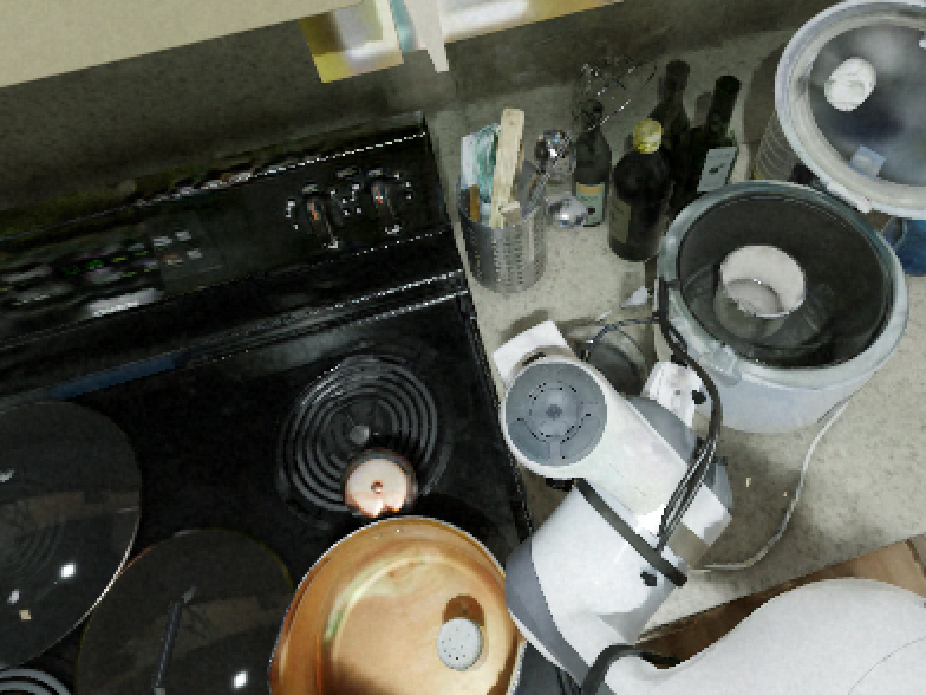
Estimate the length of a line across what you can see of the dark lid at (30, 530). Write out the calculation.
True size ≈ 30.1 cm
Endpoints: (30, 402), (30, 658)
Size in pixels = 658 − 402 = 256 px
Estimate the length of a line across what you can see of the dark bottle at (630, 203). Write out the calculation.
True size ≈ 7.7 cm
Endpoints: (609, 202), (668, 207)
Size in pixels = √((668 − 609)² + (207 − 202)²) = 59 px
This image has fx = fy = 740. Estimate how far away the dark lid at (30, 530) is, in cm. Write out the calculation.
Depth = focal length × true size / size in pixels = 740 × 30.1 / 256 = 87.0 cm
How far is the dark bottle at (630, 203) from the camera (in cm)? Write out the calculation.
Depth = focal length × true size / size in pixels = 740 × 7.7 / 59 = 96.6 cm
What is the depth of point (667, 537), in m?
0.479
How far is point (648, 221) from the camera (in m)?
0.995
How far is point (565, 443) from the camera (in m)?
0.473
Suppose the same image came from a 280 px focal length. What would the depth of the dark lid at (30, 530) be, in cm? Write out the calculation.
Depth = focal length × true size / size in pixels = 280 × 30.1 / 256 = 32.9 cm
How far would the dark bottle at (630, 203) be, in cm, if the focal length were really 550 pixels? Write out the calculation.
Depth = focal length × true size / size in pixels = 550 × 7.7 / 59 = 71.8 cm
